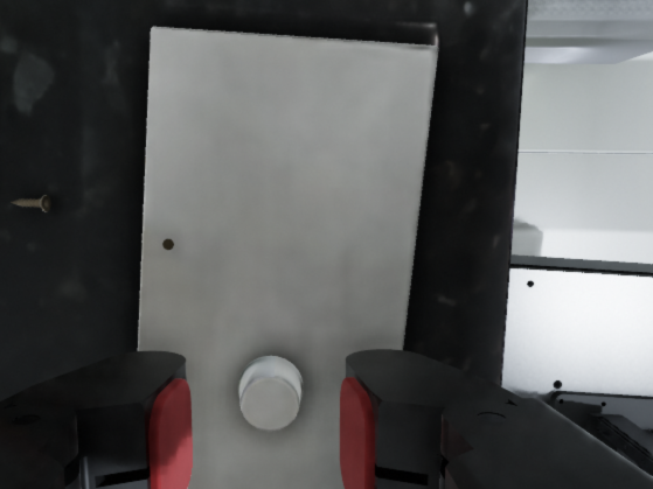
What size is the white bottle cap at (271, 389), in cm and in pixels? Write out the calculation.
Real span ~ 2.7 cm
Opposite edges: (271, 356), (271, 430)
Span in pixels = 430 - 356 = 74 px
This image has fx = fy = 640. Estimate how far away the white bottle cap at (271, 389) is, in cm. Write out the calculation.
Distance from the camera = focal length * real span / span in pixels = 640 * 2.7 / 74 = 23.4 cm
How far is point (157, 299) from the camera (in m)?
0.236
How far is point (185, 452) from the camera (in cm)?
18.4
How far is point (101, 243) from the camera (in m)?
0.251
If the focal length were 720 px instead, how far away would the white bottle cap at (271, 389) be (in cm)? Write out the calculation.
Distance from the camera = focal length * real span / span in pixels = 720 * 2.7 / 74 = 26.3 cm
